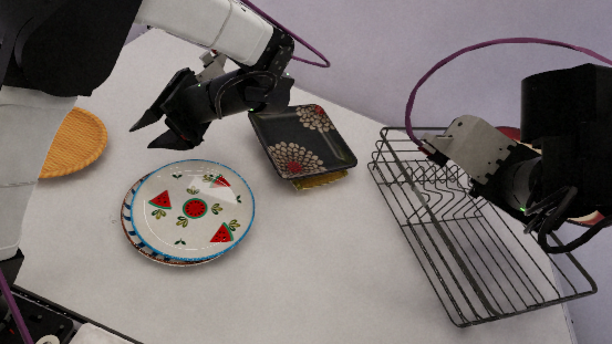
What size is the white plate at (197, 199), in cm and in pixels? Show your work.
True size ≈ 20.3 cm
Edges: (130, 210), (255, 210)
Size in pixels = 255 - 130 = 125 px
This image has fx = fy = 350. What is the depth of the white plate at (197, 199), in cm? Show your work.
Depth = focal length × true size / size in pixels = 350 × 20.3 / 125 = 56.8 cm
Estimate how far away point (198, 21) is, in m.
0.332
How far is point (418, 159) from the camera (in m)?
0.883
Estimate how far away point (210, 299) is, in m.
0.522
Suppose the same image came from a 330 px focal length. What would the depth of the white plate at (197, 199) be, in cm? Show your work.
Depth = focal length × true size / size in pixels = 330 × 20.3 / 125 = 53.6 cm
